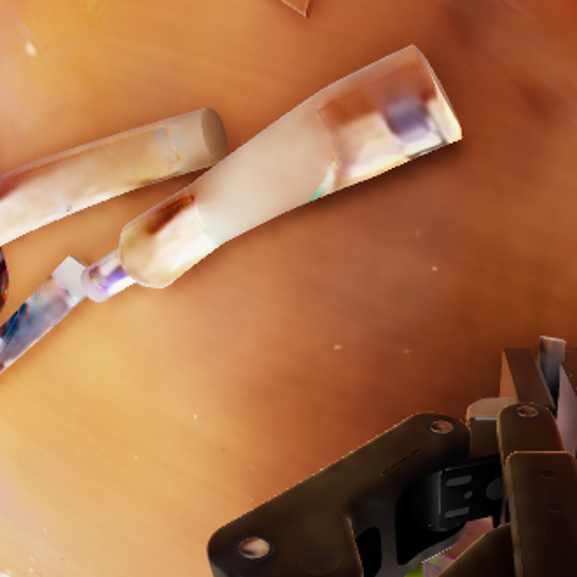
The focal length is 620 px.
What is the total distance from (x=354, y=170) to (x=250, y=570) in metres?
0.143

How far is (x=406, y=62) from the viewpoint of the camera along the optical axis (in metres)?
0.178

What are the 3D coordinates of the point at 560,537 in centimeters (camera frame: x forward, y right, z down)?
(7.4, 3.6, 3.5)

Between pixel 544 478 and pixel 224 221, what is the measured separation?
6.11 inches

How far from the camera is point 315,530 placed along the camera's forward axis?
0.090 metres

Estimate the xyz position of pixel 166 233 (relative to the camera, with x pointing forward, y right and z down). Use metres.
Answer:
(0.224, -0.045, -0.020)

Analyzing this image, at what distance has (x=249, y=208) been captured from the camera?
215 millimetres

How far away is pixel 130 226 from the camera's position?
0.232 metres

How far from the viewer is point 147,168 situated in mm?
233

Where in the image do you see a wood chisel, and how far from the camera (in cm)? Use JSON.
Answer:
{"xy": [394, 125], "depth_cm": 18.3}

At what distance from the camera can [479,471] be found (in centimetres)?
11.3

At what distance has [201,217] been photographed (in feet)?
0.720

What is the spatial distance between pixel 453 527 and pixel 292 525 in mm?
44

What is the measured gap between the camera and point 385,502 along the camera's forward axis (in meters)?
0.102
